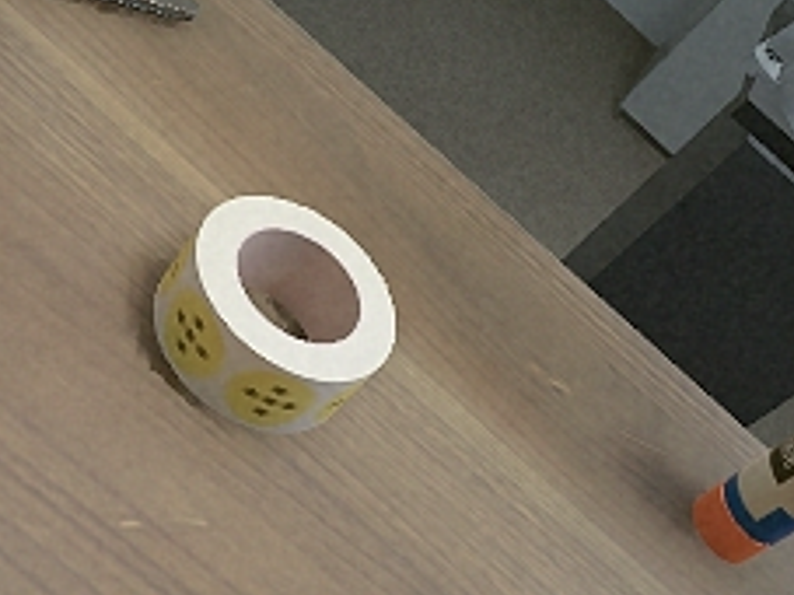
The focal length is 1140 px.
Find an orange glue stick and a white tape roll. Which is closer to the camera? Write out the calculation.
Orange glue stick: pixel (781, 505), depth ≈ 37.7 cm
White tape roll: pixel (316, 257), depth ≈ 33.4 cm
Depths: 33.4 < 37.7
Closer: white tape roll
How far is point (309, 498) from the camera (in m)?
0.31
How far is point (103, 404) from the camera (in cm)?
29.1
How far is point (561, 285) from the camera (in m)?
0.44
